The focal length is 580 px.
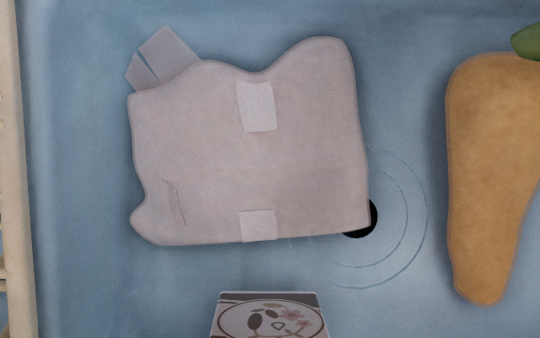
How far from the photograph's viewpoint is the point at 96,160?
0.221 metres

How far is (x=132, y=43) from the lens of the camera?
230 millimetres

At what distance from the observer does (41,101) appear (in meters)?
0.185

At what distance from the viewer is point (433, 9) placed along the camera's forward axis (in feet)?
0.746

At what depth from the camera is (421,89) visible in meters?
0.235

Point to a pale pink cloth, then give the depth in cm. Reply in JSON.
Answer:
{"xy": [273, 179], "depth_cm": 22.4}

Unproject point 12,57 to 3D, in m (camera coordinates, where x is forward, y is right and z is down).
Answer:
(0.175, -0.077, -0.034)

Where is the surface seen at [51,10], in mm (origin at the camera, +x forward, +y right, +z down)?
(183, -69, -50)

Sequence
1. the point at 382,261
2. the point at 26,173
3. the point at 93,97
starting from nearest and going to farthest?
the point at 26,173 < the point at 93,97 < the point at 382,261

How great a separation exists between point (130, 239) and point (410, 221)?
0.388ft

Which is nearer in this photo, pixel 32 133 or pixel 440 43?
pixel 32 133

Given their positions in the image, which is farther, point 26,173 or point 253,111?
point 253,111

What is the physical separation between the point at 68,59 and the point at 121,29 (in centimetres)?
3.4

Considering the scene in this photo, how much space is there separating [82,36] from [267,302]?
116 millimetres

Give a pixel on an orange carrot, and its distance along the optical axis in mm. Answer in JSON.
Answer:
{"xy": [486, 196], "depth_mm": 212}

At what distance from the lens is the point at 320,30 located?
230 mm

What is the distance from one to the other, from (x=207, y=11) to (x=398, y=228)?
4.66 inches

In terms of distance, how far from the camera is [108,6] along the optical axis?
0.701ft

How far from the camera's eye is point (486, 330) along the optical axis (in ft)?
0.821
